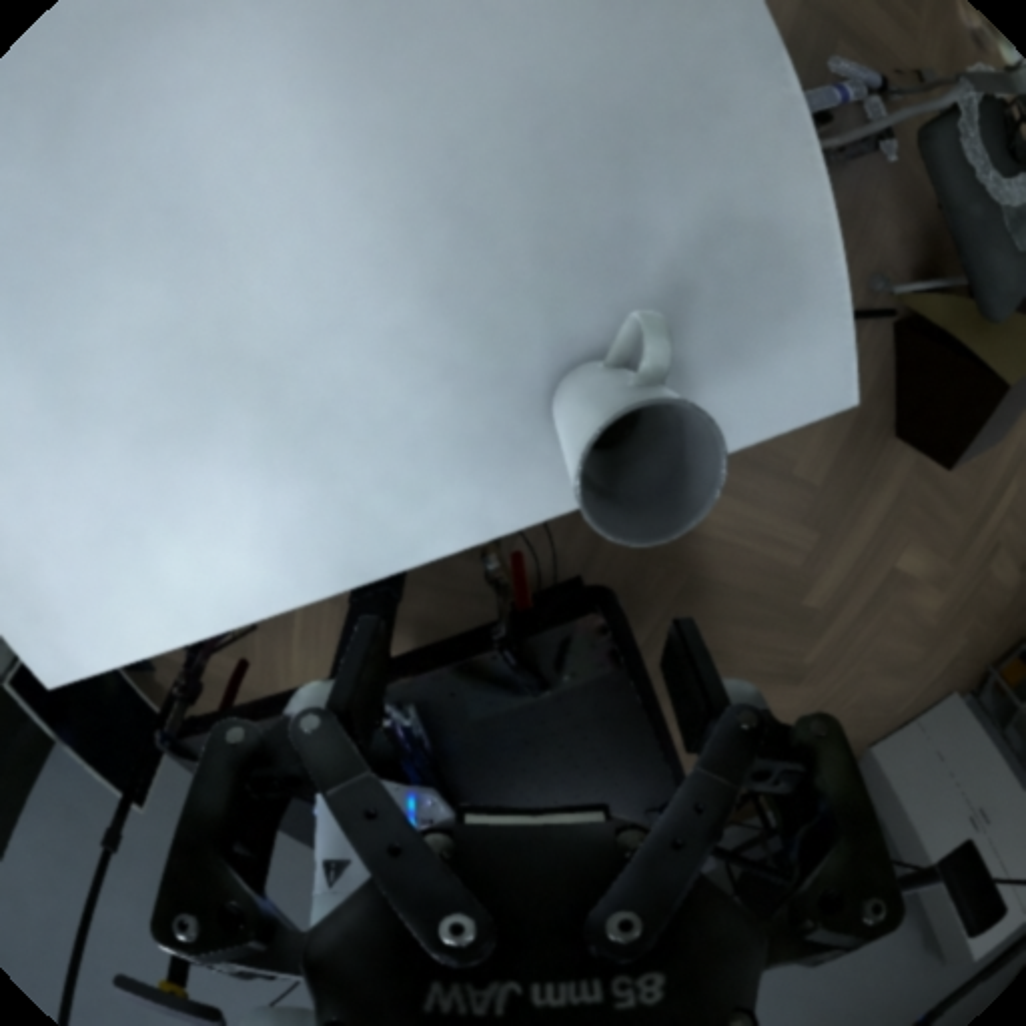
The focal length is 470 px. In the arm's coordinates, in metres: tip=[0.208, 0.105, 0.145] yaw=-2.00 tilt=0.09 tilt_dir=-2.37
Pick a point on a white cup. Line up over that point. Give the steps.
White cup: pixel (674, 475)
Where the gripper would land: (494, 409)
Gap right in the image ≈ 0.107 m
Gap up in the image ≈ -0.017 m
Image right, in the arm's axes = (cos(yaw), sin(yaw)) = (cos(-2.00), sin(-2.00)) = (-0.416, -0.909)
Image up, in the arm's axes = (-sin(yaw), cos(yaw)) = (0.909, -0.416)
Move = gap right × image right + gap up × image up = 0.107 × (-0.416, -0.909) + (-0.017) × (0.909, -0.416) = (-0.060, -0.090) m
Goal = tip + move = (0.208, 0.105) + (-0.060, -0.090) = (0.148, 0.015) m
Length of the move = √((-0.060)² + (-0.090)²) = 0.108 m
Already lined up (within 0.02 m)? 0.108 ≥ 0.02, so no
